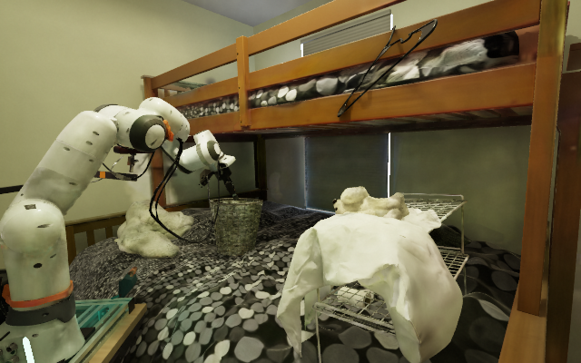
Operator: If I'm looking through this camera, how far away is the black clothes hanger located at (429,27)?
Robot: 0.61 metres
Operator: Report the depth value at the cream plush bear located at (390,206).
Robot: 0.69 metres
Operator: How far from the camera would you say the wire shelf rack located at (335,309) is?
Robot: 0.66 metres
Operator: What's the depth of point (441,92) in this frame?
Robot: 0.76 metres
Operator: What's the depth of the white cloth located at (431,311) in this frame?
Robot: 0.49 metres
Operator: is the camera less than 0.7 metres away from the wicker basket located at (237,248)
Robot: no
